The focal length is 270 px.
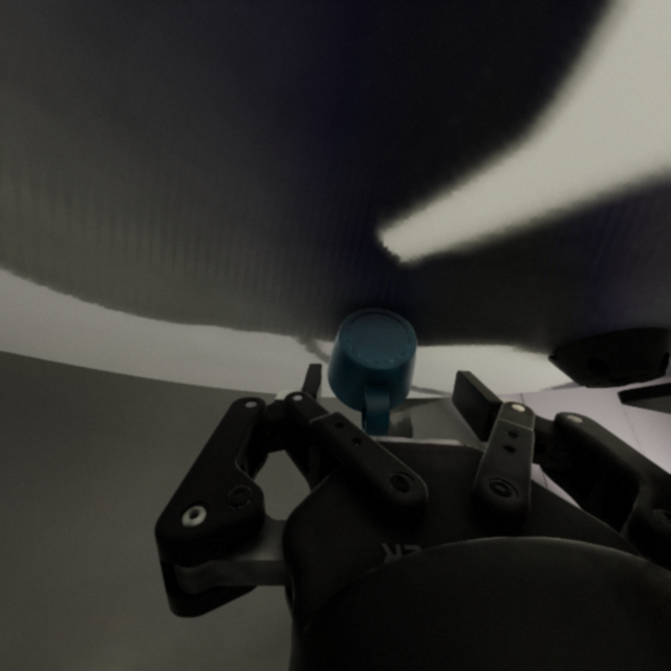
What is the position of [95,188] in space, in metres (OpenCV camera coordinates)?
(-0.089, -0.054, 0.099)

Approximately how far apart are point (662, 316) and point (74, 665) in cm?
80.9

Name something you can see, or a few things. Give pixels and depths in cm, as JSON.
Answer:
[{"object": "blue cup", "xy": [368, 382], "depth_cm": 14.7}]

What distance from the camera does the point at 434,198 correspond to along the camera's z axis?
10.0 cm

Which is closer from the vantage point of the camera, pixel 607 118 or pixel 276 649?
pixel 607 118

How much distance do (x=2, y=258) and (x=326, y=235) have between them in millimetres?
165

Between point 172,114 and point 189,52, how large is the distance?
1.7 centimetres

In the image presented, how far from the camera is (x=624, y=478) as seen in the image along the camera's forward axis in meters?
0.083

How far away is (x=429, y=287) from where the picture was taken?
0.486 feet

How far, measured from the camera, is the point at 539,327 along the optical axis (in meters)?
0.185

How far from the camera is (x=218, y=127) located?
0.263 ft

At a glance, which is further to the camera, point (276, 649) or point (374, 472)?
point (276, 649)

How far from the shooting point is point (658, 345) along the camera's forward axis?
0.594ft

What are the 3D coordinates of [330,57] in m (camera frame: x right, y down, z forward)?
(-0.001, -0.068, 0.066)

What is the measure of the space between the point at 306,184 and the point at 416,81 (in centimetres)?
4.2

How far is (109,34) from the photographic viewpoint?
0.063 m

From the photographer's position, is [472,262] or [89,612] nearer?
[472,262]

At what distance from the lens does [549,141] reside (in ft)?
0.267
